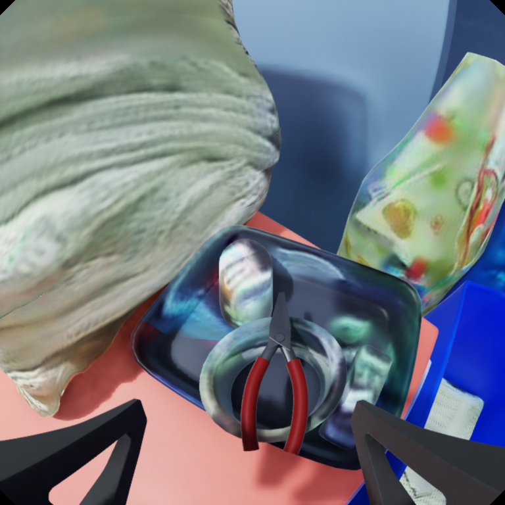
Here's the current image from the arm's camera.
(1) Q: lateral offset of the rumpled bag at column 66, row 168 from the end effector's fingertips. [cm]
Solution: 11.5 centimetres left.
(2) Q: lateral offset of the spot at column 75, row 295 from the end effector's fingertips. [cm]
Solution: 12.6 centimetres left.
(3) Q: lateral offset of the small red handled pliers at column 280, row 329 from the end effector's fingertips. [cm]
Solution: 2.0 centimetres right.
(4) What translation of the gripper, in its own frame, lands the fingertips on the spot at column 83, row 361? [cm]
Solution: 13.1 centimetres left / 2.8 centimetres down / 5.8 centimetres forward.
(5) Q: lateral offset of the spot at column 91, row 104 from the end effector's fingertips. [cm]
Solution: 10.8 centimetres left.
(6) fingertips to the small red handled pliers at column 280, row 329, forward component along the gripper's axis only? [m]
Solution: 0.071 metres.
